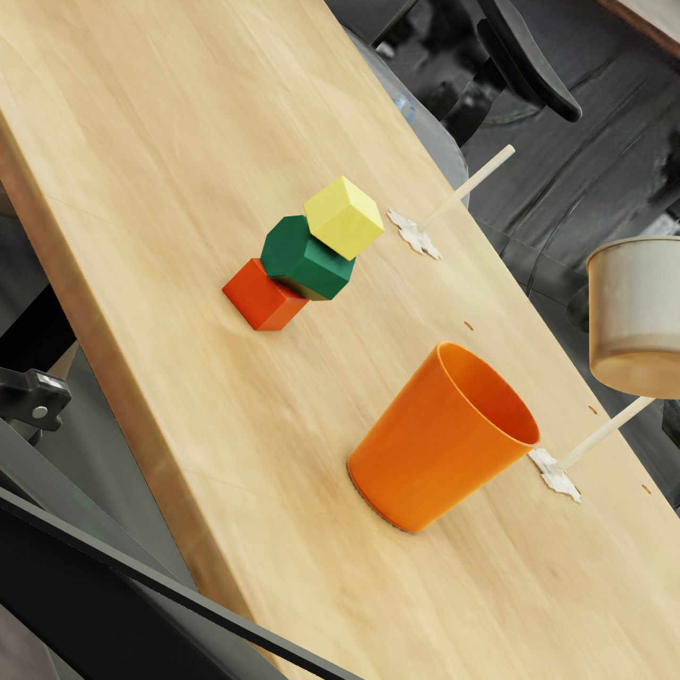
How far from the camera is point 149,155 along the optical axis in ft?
4.068

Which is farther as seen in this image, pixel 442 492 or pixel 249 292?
pixel 249 292

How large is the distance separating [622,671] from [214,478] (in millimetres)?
325

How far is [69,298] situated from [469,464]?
226 millimetres

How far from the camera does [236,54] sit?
153.4cm

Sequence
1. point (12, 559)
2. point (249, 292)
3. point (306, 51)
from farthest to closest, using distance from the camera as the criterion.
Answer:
point (306, 51) → point (249, 292) → point (12, 559)

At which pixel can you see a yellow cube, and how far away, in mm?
(325, 213), 1133 mm

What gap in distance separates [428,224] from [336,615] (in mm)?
589

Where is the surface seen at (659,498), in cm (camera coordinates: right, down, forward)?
(23.2, 11.5, 147.9)

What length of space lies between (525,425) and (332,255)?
0.146 meters

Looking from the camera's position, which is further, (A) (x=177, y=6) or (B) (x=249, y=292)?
(A) (x=177, y=6)

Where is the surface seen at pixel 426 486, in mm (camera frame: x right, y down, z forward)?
(46, 78, 1077)

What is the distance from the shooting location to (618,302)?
39.88 inches

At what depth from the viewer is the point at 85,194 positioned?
3.689 ft

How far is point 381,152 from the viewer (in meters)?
1.626

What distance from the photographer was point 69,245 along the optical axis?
105.8 centimetres

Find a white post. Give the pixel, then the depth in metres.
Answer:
(555, 479), 1.332 metres

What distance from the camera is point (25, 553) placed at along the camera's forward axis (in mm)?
414

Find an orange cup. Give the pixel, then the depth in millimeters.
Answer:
(416, 479), 1075 millimeters

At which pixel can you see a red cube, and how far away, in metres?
(266,295), 1.150 metres

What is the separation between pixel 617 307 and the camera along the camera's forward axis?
1012mm
